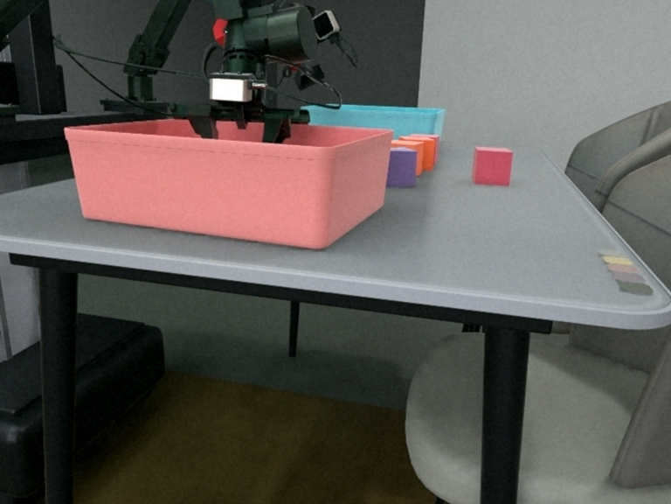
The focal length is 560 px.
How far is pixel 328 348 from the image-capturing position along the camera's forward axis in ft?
6.534

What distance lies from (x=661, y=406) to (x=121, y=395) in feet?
3.967

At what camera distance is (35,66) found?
3.652 ft

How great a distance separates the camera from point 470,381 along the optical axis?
0.866 meters

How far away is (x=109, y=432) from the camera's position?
4.850 feet

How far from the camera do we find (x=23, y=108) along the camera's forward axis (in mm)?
1146

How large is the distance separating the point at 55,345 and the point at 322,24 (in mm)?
767

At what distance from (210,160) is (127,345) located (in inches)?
40.32

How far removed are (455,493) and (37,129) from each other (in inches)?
37.46

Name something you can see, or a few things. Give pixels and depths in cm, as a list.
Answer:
- red block [483,170]: 95.7 cm
- pink bin [179,185]: 58.6 cm

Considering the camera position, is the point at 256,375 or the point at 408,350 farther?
the point at 408,350

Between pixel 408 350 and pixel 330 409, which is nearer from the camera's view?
pixel 330 409

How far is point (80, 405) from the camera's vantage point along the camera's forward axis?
4.091 ft

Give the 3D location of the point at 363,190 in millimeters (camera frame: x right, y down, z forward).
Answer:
(32, -72, 648)

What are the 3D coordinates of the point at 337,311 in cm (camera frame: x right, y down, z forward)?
(0.9, 24.6, 232.2)

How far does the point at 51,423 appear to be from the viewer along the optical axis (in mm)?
756

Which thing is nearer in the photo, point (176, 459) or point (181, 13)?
point (181, 13)

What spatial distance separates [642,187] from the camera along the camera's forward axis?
0.914 meters
